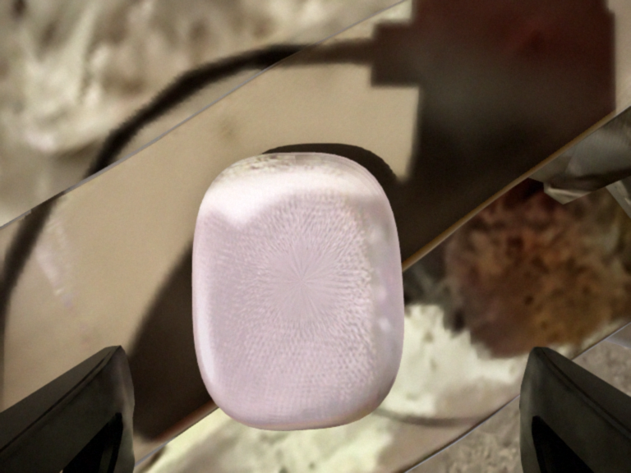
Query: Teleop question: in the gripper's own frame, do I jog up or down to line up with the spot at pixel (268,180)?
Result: up
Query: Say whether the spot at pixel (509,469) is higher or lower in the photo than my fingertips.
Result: lower
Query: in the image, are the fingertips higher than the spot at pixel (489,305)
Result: no
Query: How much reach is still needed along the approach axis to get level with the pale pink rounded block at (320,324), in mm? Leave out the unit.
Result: 16
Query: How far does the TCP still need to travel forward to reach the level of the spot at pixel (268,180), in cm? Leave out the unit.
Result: 3.7
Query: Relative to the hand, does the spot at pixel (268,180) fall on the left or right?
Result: left
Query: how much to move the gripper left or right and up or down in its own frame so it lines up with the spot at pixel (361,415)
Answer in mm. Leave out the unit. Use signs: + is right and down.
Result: 9, 21
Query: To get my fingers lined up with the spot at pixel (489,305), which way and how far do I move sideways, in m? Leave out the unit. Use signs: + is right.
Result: 0.094
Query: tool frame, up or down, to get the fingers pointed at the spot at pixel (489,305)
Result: down
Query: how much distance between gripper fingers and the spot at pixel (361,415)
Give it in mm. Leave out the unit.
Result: 25
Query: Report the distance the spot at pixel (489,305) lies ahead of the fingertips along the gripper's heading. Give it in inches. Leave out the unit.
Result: 6.5
